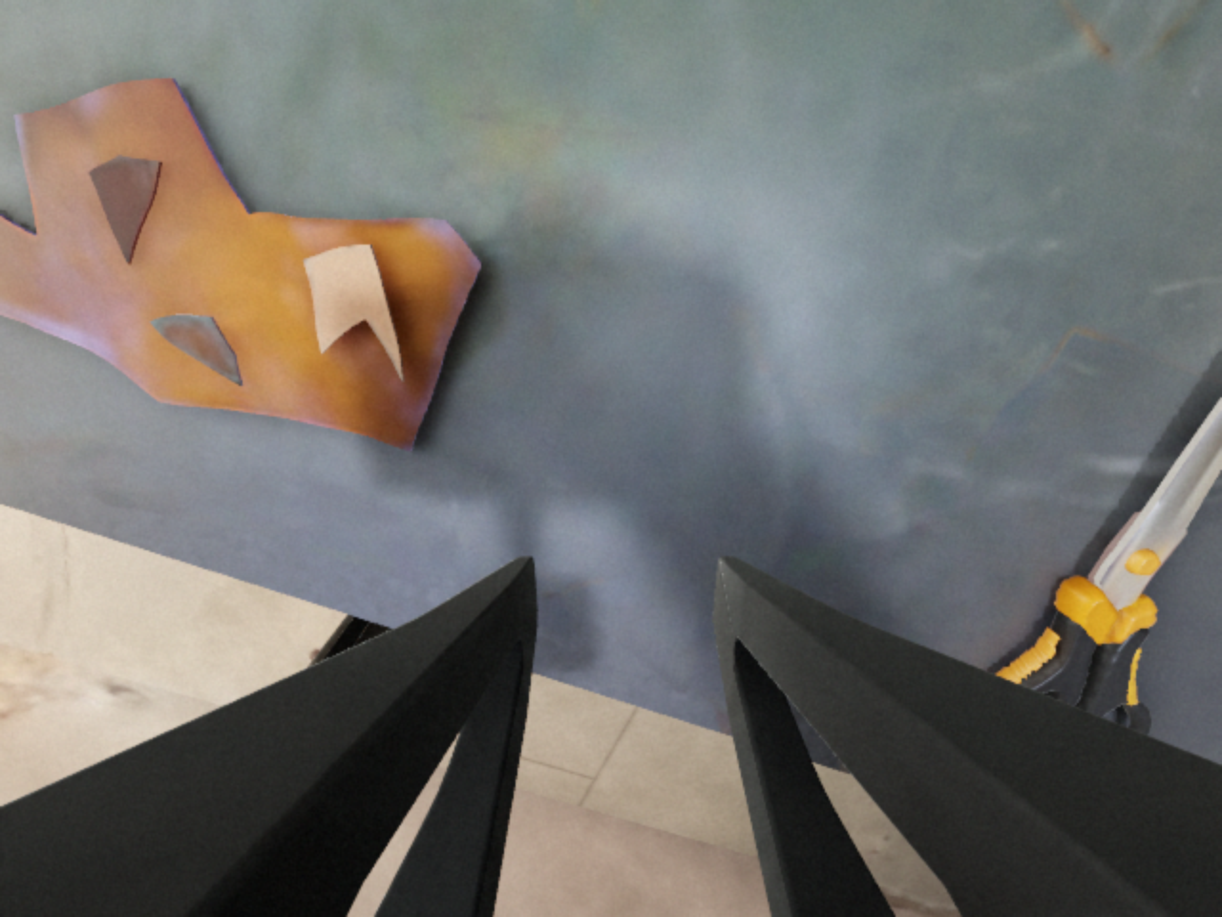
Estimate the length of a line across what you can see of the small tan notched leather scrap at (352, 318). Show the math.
True size ~ 2.4 cm
Edge pixels: (315, 328), (389, 310)
Size in pixels = sqrt((389 - 315)**2 + (328 - 310)**2) = 76 px
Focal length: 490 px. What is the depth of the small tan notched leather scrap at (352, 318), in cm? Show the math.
Depth = focal length * true size / size in pixels = 490 * 2.4 / 76 = 15.5 cm
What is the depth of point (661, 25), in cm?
12.7
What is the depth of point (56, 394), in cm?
16.5
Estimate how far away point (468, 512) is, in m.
0.180
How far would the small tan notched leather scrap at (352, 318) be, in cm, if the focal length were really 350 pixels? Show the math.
Depth = focal length * true size / size in pixels = 350 * 2.4 / 76 = 11.1 cm
